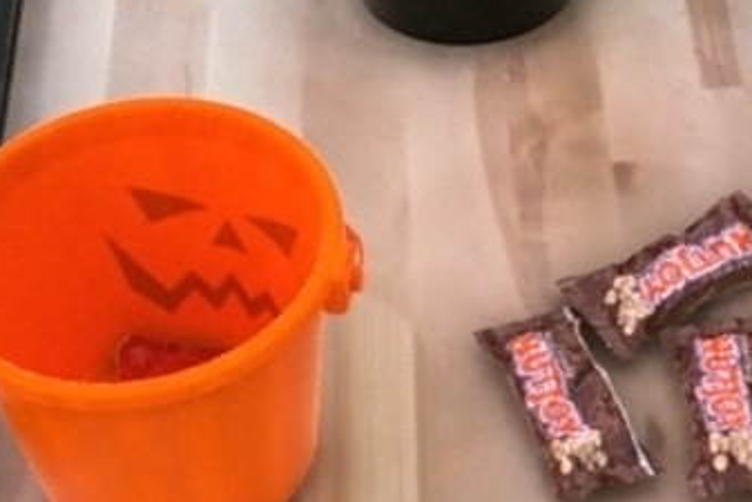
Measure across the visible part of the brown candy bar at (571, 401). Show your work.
Real span ≈ 3.7 cm
Edges: (531, 422), (611, 382)
Apparent span = √((611 - 531)² + (422 - 382)²) = 89 px
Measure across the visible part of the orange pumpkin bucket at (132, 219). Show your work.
Real span ≈ 17.0 cm
Edges: (46, 121), (293, 492)
Apparent span = √((293 - 46)² + (492 - 121)²) = 446 px
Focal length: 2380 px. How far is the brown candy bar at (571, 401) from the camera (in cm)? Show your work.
Depth = focal length · real span / apparent span = 2380 · 3.7 / 89 = 98.9 cm
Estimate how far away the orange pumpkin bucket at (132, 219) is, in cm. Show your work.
Depth = focal length · real span / apparent span = 2380 · 17.0 / 446 = 90.7 cm
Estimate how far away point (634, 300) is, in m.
0.971
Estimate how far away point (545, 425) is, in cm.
92.0
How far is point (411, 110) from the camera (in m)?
1.081
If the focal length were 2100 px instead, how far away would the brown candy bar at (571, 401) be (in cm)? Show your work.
Depth = focal length · real span / apparent span = 2100 · 3.7 / 89 = 87.3 cm
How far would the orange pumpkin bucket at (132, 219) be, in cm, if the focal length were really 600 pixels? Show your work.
Depth = focal length · real span / apparent span = 600 · 17.0 / 446 = 22.9 cm
